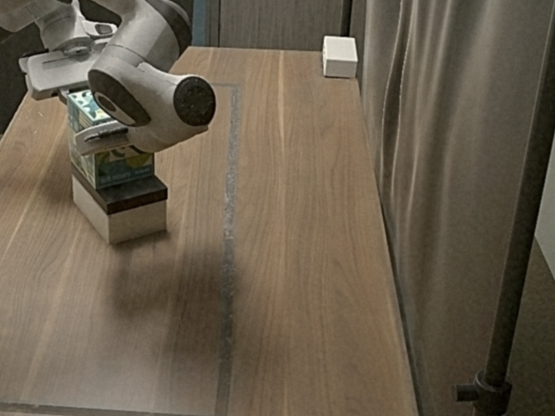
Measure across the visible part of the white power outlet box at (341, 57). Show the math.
True size ~ 8.0 cm
Opposite edges: (322, 57), (357, 57)
Apparent size = 357 - 322 = 35 px
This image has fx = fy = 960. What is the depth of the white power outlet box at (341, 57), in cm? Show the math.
Distance from the camera = focal length * true size / apparent size = 960 * 8.0 / 35 = 219.4 cm
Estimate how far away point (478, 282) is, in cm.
99.1
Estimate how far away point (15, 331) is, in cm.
140.5
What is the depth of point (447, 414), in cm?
113.1
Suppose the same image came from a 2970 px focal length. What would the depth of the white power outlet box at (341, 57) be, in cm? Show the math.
Distance from the camera = focal length * true size / apparent size = 2970 * 8.0 / 35 = 678.9 cm
